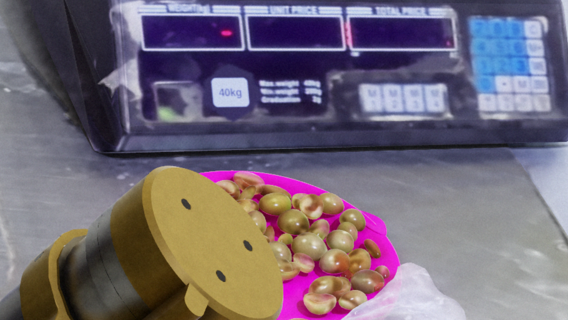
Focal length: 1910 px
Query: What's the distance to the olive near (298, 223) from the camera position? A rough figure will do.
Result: about 1.2 m
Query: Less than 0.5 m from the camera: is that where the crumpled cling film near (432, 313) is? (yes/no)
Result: no
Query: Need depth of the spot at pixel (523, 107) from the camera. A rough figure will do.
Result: about 1.4 m
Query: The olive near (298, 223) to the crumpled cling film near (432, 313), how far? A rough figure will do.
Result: about 0.1 m
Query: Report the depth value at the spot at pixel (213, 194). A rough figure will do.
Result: about 0.6 m
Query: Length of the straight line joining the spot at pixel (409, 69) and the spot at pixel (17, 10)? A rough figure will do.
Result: about 0.3 m
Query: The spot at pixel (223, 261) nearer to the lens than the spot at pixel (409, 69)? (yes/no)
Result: yes
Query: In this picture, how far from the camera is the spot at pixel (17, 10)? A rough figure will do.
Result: about 1.4 m
